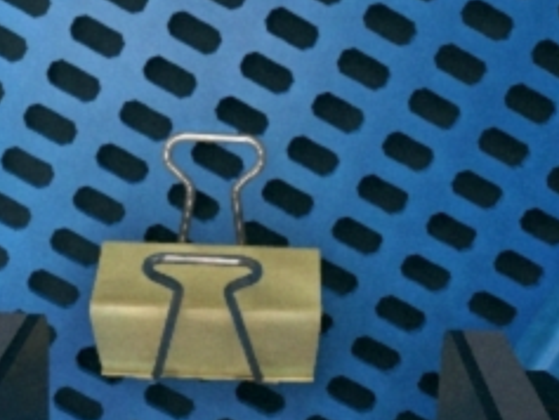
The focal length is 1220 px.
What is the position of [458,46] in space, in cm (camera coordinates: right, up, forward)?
(2.6, 2.4, 17.5)

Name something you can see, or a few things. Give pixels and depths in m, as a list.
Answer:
- gold binder clip (173,305): 0.162 m

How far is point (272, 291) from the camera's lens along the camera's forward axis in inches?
6.79

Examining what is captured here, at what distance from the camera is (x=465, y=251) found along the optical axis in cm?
18.3

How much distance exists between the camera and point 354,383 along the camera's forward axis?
0.192 metres

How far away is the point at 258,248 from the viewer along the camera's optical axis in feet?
0.589

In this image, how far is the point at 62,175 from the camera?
0.590 feet

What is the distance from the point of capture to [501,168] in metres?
0.180

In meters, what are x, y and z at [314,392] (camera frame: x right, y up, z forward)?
(0.005, -0.028, 0.189)

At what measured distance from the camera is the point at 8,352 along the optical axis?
136 millimetres

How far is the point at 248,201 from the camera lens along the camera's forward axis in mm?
181
